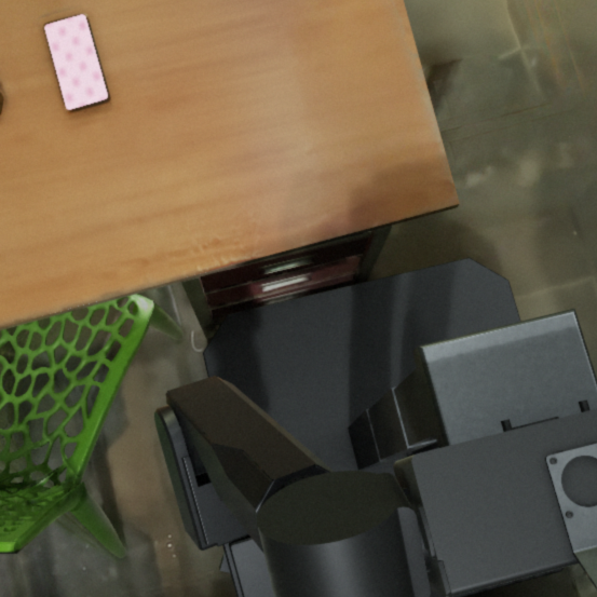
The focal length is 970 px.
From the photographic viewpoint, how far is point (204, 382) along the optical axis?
114.9cm

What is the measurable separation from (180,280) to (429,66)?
43.05 inches

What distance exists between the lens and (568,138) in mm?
2209

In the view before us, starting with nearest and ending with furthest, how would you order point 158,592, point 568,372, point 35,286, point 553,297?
1. point 568,372
2. point 35,286
3. point 158,592
4. point 553,297

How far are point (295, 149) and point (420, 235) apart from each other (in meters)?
0.775

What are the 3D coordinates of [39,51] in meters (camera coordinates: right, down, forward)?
(-0.391, -0.373, 1.454)

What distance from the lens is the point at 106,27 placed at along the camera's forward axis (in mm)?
1465

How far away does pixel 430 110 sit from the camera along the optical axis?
1451 millimetres

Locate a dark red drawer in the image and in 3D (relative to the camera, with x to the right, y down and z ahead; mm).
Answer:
(280, 281), at (-33, -31, 1738)

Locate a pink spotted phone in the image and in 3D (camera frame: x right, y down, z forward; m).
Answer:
(79, 79), at (-0.326, -0.326, 1.436)

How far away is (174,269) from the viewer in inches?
54.70

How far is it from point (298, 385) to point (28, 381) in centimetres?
62.5

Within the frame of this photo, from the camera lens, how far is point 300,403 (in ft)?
5.938

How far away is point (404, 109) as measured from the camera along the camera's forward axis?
1.450 m

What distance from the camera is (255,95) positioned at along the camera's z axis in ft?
4.751

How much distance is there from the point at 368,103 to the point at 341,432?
2.120 ft

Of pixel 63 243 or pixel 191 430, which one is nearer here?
pixel 191 430

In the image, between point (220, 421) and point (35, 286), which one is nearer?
point (220, 421)

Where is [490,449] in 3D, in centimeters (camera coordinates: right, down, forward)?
(15.3, 12.0, 77.0)
